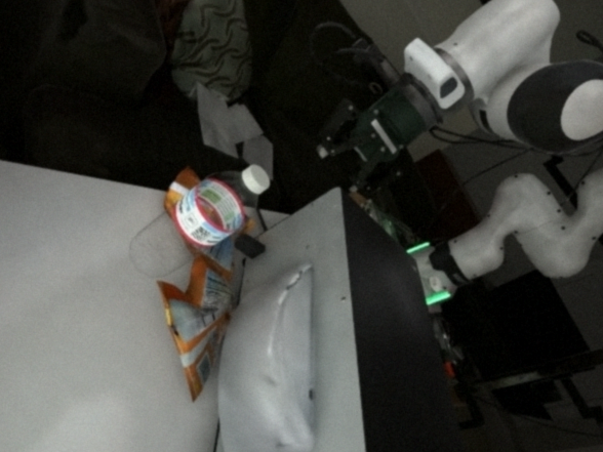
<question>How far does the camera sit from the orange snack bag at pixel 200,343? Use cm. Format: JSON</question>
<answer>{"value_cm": 38.5}</answer>
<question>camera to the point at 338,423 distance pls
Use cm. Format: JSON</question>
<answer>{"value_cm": 29.4}</answer>
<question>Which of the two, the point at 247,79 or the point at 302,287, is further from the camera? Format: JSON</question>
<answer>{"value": "point at 247,79"}</answer>
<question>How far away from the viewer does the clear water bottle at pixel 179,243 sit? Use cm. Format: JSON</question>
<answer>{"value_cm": 38.1}</answer>
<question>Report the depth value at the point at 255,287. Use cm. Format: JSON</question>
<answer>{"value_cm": 48.6}</answer>
